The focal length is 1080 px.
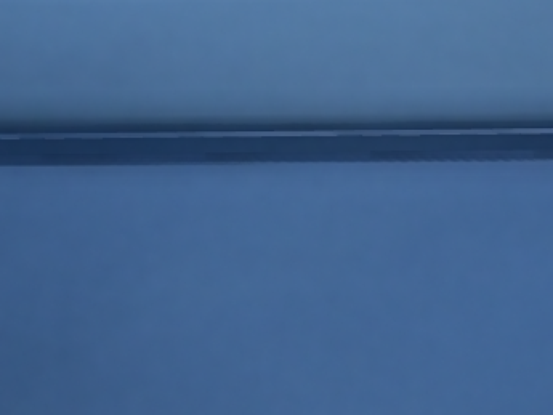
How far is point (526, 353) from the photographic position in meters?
0.07

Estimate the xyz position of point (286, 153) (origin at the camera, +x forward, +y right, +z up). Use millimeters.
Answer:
(70, 1, 3)

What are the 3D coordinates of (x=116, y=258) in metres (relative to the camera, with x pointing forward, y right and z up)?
(0.070, -0.010, -0.003)

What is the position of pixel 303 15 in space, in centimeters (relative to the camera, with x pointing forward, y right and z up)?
(6.8, 0.2, 1.2)

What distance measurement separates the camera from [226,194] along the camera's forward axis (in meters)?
0.07

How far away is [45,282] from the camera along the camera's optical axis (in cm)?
7.1

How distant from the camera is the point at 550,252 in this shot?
0.07 meters

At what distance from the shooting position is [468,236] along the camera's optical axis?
6.9 cm

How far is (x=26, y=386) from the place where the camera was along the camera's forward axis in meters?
0.07

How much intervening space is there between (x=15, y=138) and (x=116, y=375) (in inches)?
0.65

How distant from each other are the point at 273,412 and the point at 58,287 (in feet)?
0.05

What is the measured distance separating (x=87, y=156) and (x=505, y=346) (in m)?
0.03

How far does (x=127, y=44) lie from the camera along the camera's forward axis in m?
0.07

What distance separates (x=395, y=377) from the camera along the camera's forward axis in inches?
2.75

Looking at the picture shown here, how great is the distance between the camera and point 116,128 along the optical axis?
0.07 meters
